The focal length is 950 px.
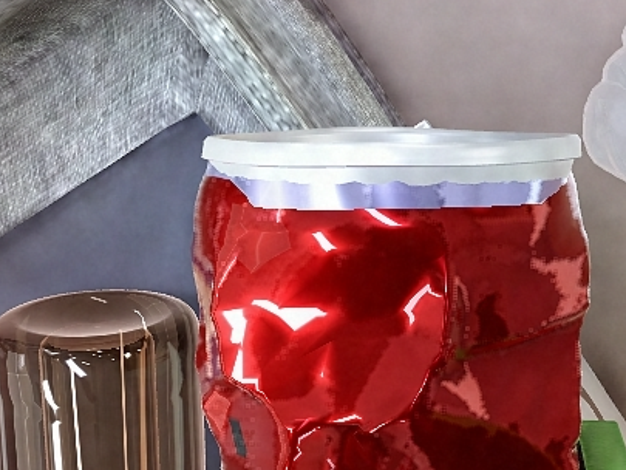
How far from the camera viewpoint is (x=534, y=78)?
0.815 ft

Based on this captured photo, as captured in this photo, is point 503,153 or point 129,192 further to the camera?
point 129,192

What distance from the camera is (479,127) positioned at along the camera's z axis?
25.3 centimetres

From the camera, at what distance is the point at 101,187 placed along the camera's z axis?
265mm

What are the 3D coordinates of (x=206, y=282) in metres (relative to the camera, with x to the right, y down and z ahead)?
(-0.013, 0.006, 0.120)

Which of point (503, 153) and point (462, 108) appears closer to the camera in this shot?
point (503, 153)

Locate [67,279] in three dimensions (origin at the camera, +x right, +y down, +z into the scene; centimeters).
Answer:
(-6.8, 1.2, 27.2)

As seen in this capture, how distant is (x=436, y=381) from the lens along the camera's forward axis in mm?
109

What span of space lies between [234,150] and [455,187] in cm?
2.6

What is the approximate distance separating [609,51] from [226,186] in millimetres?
162

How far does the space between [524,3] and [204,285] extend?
15.6 cm

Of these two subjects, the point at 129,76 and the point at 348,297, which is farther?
the point at 129,76

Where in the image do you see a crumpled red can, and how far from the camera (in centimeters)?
(391,412), 11.0 centimeters

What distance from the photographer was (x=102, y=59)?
25.3cm

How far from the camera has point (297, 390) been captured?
0.375ft

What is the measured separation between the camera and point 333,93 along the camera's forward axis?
0.22 metres

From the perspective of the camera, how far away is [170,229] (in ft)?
0.87

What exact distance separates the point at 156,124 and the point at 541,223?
16.3 centimetres
